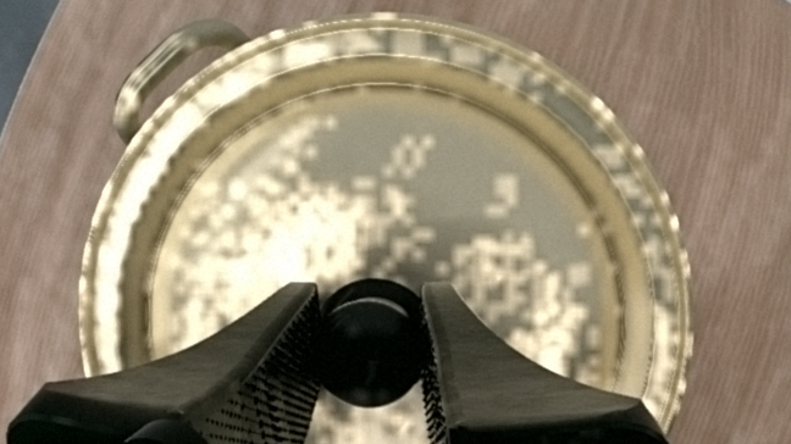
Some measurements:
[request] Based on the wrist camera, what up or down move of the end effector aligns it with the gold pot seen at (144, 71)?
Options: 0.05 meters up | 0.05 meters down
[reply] 0.05 meters up
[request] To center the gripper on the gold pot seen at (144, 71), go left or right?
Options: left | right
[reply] left
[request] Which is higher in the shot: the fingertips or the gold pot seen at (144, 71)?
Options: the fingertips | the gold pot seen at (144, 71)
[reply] the gold pot seen at (144, 71)
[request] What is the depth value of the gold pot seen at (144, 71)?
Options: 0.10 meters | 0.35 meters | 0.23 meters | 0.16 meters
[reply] 0.16 meters
